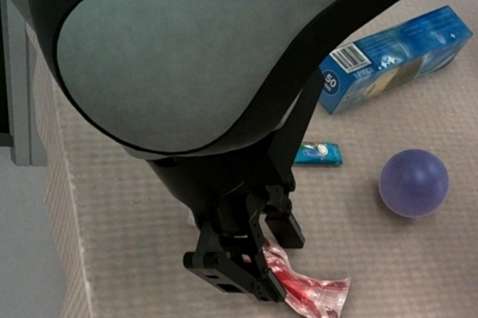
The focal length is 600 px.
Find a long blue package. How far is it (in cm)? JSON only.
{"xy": [423, 38], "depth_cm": 64.6}
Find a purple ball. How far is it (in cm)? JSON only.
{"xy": [405, 191], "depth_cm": 53.7}
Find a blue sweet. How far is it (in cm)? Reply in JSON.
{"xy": [317, 155], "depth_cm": 57.6}
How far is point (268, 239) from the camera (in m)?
0.510
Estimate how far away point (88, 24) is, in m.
0.188
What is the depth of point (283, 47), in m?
0.189
